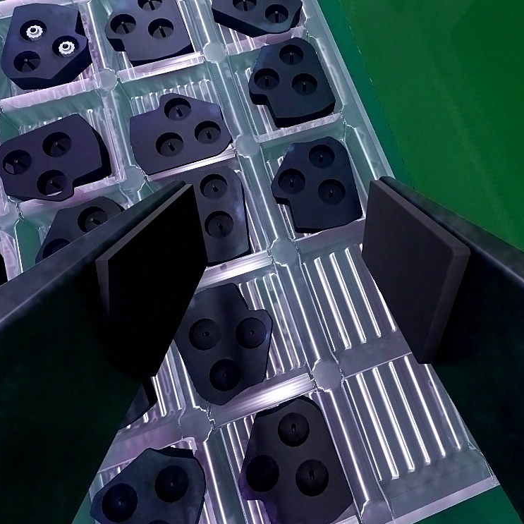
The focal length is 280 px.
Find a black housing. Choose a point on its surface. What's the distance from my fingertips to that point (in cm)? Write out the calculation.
Where the fingertips would meet: at (285, 222), depth ≈ 9.7 cm
Black housing: at (298, 180), depth ≈ 14.0 cm
Ahead = object depth − fingertip depth = 14.0 − 9.7 = 4.3 cm
Right of the fingertips ≈ 0.4 cm
Down from the fingertips ≈ -2.9 cm
Straight-line distance = √(ahead² + right² + down²) = √(4.3² + 0.4² + (-2.9)²) = 5.2 cm
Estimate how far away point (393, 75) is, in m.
0.165
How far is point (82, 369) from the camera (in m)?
0.042
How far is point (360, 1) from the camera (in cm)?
17.4
